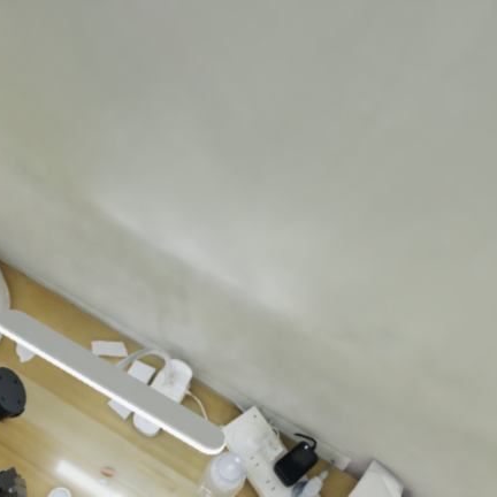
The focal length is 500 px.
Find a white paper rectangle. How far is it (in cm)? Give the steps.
Location: (102, 346)
Edge pixels: (92, 347), (125, 349)
Apparent span = sqrt((125 - 92)**2 + (349 - 347)**2) = 33 px
Real span ~ 5.5 cm
Distance from the camera = focal length * real span / apparent span = 500 * 5.5 / 33 = 83.3 cm
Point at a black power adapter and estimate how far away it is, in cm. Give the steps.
Location: (306, 457)
Edge pixels: (278, 478), (316, 446)
Apparent span = sqrt((316 - 278)**2 + (478 - 446)**2) = 50 px
Real span ~ 7.9 cm
Distance from the camera = focal length * real span / apparent span = 500 * 7.9 / 50 = 79.0 cm
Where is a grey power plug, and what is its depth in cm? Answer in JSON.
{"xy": [299, 489], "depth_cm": 76.1}
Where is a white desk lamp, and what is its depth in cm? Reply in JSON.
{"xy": [78, 360], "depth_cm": 51.9}
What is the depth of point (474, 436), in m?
0.611
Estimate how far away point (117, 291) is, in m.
0.786
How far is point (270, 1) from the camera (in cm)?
35.3
